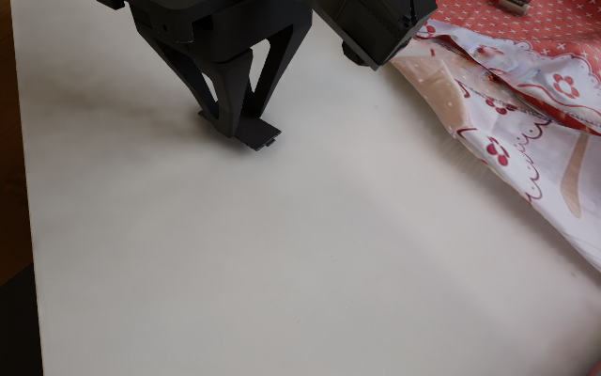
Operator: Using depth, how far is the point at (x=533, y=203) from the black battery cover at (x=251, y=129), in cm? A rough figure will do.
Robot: 19 cm
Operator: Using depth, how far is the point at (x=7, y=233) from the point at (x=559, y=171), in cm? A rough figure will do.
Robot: 121 cm
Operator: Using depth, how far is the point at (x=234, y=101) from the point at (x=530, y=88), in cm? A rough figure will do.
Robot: 24 cm
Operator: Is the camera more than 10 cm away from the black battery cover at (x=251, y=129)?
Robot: yes
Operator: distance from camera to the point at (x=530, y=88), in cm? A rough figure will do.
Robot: 30 cm
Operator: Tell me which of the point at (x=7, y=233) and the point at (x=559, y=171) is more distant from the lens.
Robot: the point at (x=7, y=233)
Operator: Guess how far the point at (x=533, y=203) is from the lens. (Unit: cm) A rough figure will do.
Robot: 24 cm
